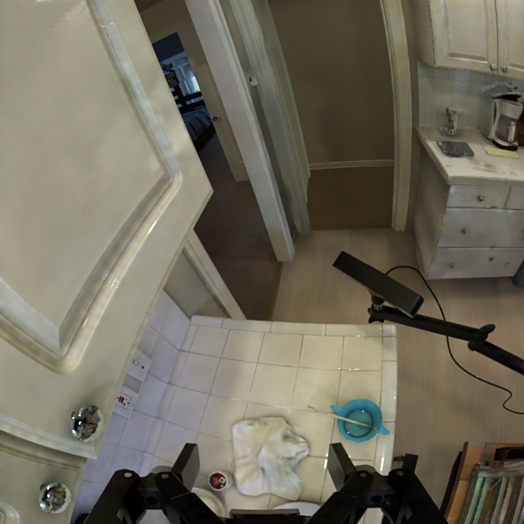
Prompt: How far am I from the spot at [162, 227], measured at the fingertips?
Response: roughly 23.0 centimetres

Prompt: to reach the spot at [154, 235] do the jaws go right?
Response: nope

Prompt: How far is it from the fingertips to the spot at [189, 188]?
Response: roughly 29.1 centimetres

